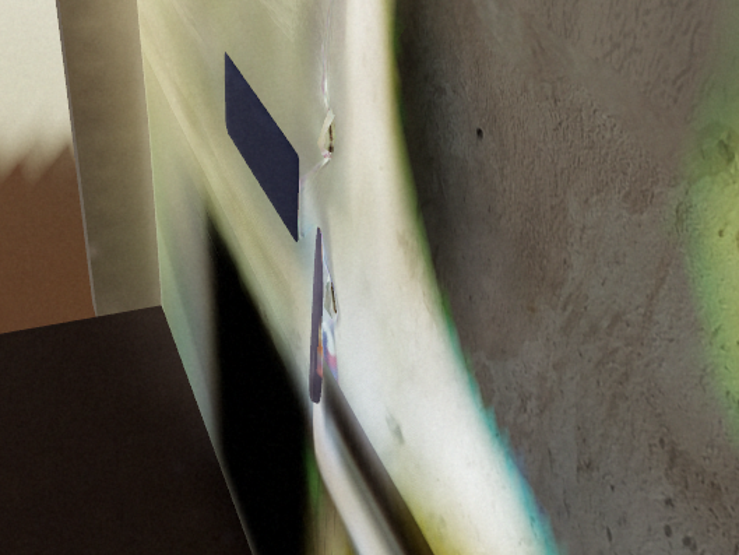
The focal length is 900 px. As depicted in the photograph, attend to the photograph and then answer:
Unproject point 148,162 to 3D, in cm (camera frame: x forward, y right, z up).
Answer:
(218.4, -53.6, 27.8)

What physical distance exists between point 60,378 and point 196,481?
47.9 cm

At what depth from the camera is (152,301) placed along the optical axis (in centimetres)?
241.7

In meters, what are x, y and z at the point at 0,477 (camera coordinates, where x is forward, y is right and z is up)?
(1.914, -0.780, -0.422)

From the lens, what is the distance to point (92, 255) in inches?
89.27

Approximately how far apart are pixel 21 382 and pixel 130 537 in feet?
1.829

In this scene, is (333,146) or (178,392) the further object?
(178,392)

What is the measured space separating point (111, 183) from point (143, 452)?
25.54 inches

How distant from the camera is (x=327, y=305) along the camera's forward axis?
104.4cm

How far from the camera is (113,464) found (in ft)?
6.449

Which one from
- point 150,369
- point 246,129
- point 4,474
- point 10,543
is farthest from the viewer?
point 150,369

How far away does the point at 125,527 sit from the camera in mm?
1833

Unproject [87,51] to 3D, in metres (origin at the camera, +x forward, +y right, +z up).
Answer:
(1.975, -0.621, 0.498)

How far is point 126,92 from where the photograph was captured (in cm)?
206.3

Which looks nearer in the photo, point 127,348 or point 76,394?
point 76,394

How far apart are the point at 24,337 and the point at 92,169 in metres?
0.485

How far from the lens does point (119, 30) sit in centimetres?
197.6

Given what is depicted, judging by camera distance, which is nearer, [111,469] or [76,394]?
[111,469]

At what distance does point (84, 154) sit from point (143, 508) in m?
0.824

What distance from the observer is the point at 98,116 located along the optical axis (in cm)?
206.9

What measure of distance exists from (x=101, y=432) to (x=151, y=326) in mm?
390

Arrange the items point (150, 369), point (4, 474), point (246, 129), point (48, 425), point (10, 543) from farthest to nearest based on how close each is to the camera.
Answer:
point (150, 369) → point (48, 425) → point (4, 474) → point (10, 543) → point (246, 129)

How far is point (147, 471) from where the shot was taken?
1957 millimetres
